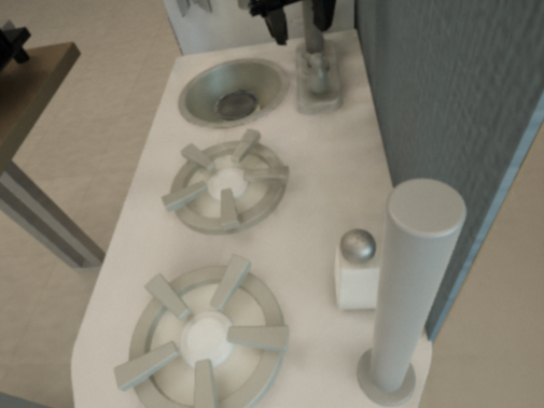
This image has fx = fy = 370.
From the lens, the tap handle at (317,69) is about 44.5 centimetres away.
The point at (321,333) is farther from the camera than the point at (442,36) by 10.7 centimetres.
The estimated depth of the sink bowl at (204,114) from the camera is 57.2 centimetres.
The white shaker at (353,290) appears at a camera distance of 28.3 centimetres.
